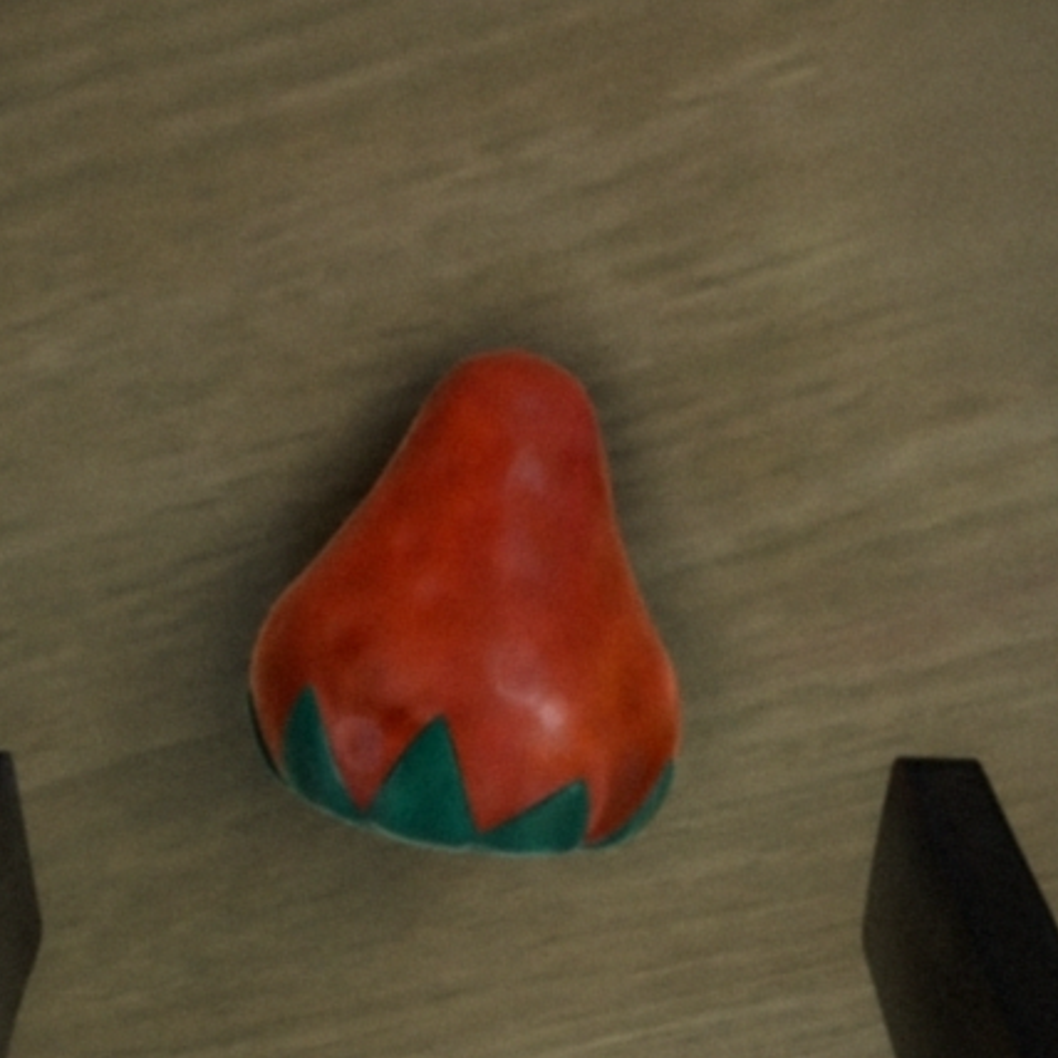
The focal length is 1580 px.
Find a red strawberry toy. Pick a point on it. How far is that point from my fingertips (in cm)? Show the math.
Where the fingertips would meet: pixel (454, 777), depth ≈ 14.4 cm
Red strawberry toy: pixel (437, 707), depth ≈ 14.6 cm
Forward = object depth - fingertip depth = 14.6 - 14.4 = 0.2 cm
Right of the fingertips ≈ -0.2 cm
Down from the fingertips ≈ -0.6 cm
Total distance = √(forward² + right² + down²) = √(0.2² + (-0.2)² + (-0.6)²) = 0.7 cm
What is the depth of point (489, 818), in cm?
14.8
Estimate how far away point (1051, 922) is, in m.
0.113
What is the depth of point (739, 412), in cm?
17.4
